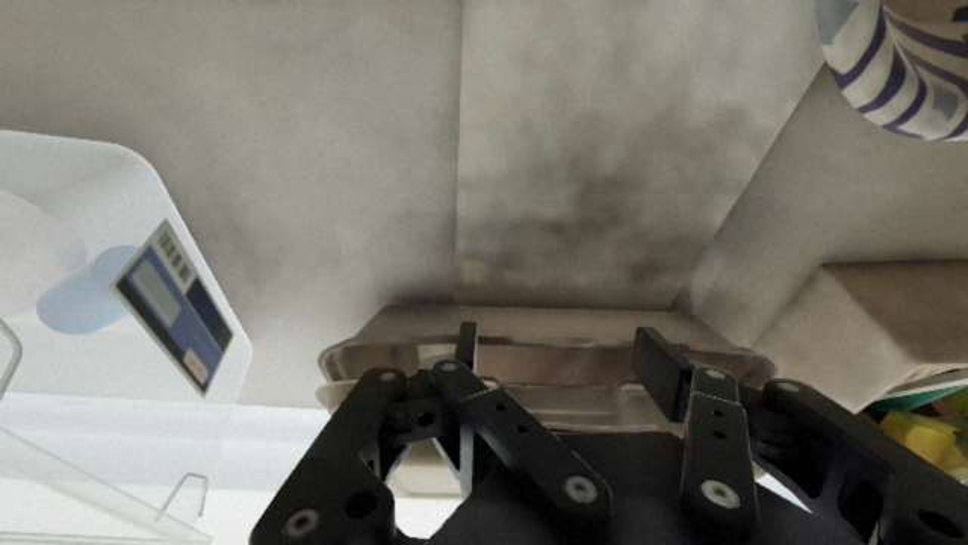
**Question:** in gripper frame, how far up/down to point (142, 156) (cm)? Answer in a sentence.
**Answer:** You'd move 8.1 centimeters up.

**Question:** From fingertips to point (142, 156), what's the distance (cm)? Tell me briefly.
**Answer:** Something like 20.0 centimeters.

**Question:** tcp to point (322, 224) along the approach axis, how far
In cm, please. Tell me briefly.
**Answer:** Approximately 2.6 centimeters.

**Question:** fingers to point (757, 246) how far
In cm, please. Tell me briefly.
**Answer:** About 11.9 centimeters from point (757, 246).

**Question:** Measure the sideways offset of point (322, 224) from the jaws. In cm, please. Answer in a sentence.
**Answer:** It comes to 11.4 centimeters left.

